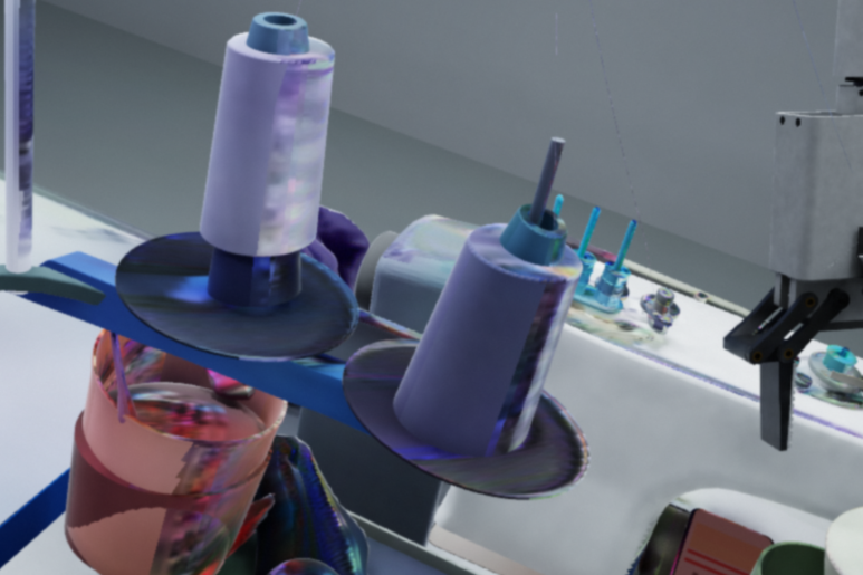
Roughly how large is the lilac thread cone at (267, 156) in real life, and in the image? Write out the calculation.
Real span ≈ 15.3 cm
Endpoints: (247, 306), (288, 14)
Span in pixels = √((288 − 247)² + (306 − 14)²) = 295 px
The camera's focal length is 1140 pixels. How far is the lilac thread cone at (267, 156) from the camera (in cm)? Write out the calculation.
Distance from the camera = focal length × real span / span in pixels = 1140 × 15.3 / 295 = 59.1 cm
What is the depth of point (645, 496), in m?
0.889
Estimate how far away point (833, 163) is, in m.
0.634
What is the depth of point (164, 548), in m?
0.715
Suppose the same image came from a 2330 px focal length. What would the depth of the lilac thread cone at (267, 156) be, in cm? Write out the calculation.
Distance from the camera = focal length × real span / span in pixels = 2330 × 15.3 / 295 = 120.8 cm
